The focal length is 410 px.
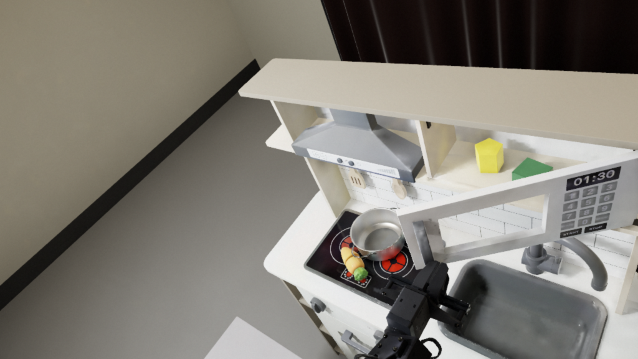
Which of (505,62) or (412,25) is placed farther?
(412,25)

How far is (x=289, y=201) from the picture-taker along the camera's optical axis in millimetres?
1985

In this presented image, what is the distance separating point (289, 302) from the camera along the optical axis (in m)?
1.581

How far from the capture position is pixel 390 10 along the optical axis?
4.763 feet

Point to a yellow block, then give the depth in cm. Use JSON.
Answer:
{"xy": [490, 157], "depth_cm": 61.2}

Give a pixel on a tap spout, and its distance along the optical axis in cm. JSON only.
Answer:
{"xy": [598, 268], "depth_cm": 62.9}

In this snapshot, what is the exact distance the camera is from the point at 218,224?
2.046m

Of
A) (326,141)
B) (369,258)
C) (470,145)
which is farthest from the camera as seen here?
(369,258)

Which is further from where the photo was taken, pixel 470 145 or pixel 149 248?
pixel 149 248

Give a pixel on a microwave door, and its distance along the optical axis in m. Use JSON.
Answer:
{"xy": [532, 203], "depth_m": 0.487}

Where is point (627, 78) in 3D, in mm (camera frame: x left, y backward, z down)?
(-368, -491, -121)

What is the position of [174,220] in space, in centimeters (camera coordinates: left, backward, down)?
(76.7, -218.4, 22.0)

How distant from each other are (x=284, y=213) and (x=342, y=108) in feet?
4.337

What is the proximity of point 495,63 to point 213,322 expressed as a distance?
143.5 cm

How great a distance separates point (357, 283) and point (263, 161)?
1.493m

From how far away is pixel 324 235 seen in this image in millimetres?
1010

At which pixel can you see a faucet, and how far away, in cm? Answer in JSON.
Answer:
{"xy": [541, 263], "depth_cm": 74.3}

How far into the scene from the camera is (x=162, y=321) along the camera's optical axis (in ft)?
5.665

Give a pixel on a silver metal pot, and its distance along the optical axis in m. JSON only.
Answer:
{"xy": [387, 234], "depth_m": 0.946}

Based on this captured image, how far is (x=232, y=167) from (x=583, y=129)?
2.055 m

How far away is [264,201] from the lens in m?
2.048

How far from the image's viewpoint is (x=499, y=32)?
1313 millimetres
